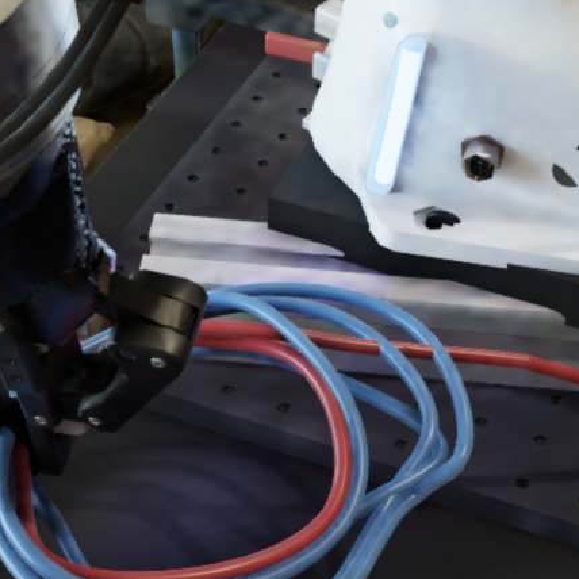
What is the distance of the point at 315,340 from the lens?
567mm

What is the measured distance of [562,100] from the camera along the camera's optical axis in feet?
2.008

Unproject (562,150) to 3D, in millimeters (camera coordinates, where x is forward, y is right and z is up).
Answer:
(627, 106, 54)

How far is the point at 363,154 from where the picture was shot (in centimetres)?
65.7

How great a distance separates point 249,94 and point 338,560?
0.996ft

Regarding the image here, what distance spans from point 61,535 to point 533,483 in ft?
0.681

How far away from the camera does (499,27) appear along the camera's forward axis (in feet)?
1.987

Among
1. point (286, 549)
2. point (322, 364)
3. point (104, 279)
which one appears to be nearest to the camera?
point (104, 279)

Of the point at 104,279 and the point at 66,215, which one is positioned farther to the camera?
the point at 104,279

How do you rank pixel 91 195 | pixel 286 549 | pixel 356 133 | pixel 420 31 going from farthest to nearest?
1. pixel 91 195
2. pixel 356 133
3. pixel 420 31
4. pixel 286 549

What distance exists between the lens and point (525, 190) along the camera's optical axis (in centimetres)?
64.3

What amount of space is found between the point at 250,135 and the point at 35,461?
1.012 feet

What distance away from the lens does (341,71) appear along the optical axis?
2.199ft

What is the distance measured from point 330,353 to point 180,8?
28.9cm

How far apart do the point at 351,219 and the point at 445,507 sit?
12.2cm

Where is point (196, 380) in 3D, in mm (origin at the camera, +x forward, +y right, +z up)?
(671, -38, -38)

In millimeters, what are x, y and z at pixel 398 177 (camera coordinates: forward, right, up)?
(655, 44, 45)

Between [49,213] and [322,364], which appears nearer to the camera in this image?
[49,213]

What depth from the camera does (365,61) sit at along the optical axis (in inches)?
25.31

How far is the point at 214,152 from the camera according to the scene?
79.9 cm

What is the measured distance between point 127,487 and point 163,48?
27.31 inches

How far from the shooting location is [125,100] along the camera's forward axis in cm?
137.2

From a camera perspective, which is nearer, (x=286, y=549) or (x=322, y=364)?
(x=286, y=549)
